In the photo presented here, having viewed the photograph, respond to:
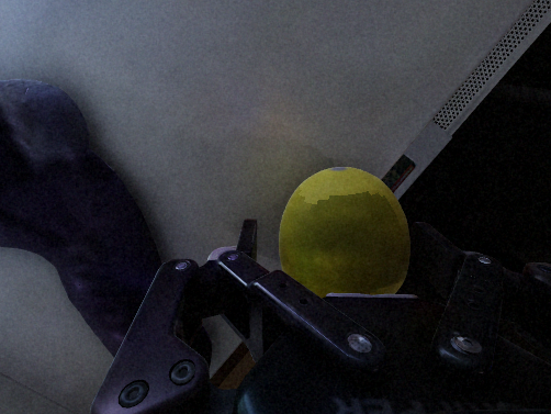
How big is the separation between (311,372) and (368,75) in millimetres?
147

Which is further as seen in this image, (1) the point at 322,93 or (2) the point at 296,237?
(1) the point at 322,93

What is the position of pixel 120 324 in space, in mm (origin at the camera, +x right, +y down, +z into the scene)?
(-98, 73, 183)

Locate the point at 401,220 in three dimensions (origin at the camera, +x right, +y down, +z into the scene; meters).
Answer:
(0.057, 0.005, 0.130)

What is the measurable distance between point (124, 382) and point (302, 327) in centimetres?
4.2

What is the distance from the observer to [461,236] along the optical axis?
2.739ft

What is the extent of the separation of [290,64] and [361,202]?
0.288 feet

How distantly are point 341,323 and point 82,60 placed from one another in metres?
0.188

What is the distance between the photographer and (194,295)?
10.5 cm

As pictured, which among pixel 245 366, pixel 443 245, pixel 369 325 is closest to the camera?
pixel 369 325

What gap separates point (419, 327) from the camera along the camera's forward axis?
8.2 cm

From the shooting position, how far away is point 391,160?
168 millimetres

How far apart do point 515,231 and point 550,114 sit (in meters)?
0.403

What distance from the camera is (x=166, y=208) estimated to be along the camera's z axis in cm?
18.2

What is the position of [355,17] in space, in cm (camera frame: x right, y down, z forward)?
(4.2, -10.2, 14.3)

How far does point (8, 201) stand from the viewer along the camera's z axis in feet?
0.512

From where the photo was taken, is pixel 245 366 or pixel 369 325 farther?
pixel 245 366

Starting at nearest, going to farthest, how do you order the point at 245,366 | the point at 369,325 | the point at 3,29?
the point at 369,325 < the point at 3,29 < the point at 245,366

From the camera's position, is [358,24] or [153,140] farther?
[153,140]

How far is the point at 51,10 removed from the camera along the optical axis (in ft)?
0.478

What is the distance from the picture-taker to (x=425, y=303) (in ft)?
0.302

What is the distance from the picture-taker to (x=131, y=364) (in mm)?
69

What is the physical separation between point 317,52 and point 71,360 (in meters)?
0.282
